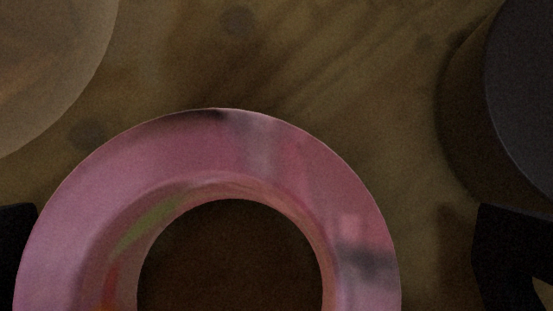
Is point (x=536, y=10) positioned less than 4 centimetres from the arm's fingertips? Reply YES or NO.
NO
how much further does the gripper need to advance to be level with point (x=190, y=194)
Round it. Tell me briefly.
The approach depth from the fingertips to point (x=190, y=194) is about 1 centimetre.
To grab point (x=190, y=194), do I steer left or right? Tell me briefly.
Compared with the jaws, point (x=190, y=194) is off to the left.
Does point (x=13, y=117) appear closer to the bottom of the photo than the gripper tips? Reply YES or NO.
NO.
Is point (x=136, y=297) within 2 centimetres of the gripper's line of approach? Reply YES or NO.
NO
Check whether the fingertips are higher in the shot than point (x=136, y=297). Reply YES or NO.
YES.
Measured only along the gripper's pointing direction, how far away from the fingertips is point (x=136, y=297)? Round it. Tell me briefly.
Along the tool axis, point (x=136, y=297) sits beyond the tool tip by 1 centimetre.
